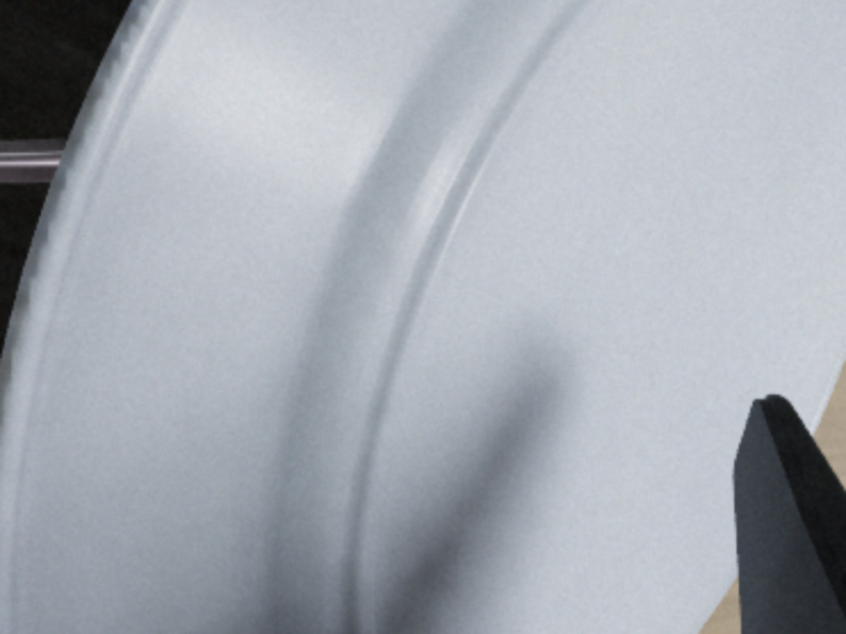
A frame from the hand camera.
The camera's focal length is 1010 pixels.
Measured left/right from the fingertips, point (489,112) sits 0.011 meters right.
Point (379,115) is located 0.033 meters from the end effector's fingertips.
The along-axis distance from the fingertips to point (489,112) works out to 0.011 meters.
